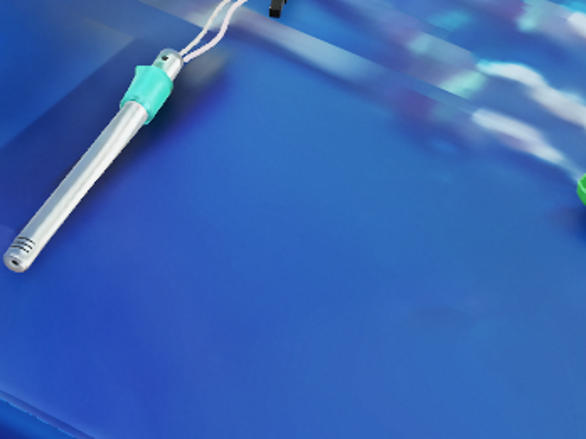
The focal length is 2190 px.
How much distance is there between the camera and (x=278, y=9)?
0.914 meters

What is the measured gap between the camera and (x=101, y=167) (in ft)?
2.748

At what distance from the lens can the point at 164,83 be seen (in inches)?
34.25

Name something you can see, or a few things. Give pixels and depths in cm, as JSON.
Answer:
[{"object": "metal tube", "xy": [132, 115], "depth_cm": 85.5}]

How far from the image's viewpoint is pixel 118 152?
2.780 feet

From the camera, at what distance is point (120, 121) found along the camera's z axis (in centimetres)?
85.2
